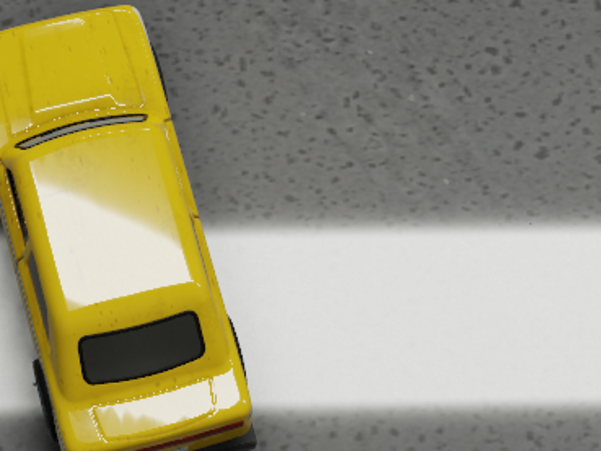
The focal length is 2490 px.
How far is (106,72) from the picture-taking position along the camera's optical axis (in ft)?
1.79

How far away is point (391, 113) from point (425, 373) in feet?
0.21

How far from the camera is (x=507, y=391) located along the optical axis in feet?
1.82

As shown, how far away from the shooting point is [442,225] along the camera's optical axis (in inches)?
22.29

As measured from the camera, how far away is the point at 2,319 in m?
0.55

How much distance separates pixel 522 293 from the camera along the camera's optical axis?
0.56m

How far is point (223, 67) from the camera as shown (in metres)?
0.58

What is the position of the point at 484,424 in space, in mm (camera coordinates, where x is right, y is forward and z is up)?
(41, 551, -44)

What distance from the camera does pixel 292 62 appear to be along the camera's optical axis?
577mm

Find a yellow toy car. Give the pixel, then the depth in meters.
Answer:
(157, 341), 0.518 meters

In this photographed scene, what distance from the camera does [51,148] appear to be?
0.53 metres

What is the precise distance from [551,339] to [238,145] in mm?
83

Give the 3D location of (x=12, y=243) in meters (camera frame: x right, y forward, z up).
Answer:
(-0.062, 0.532, -0.004)

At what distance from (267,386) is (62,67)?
0.08m
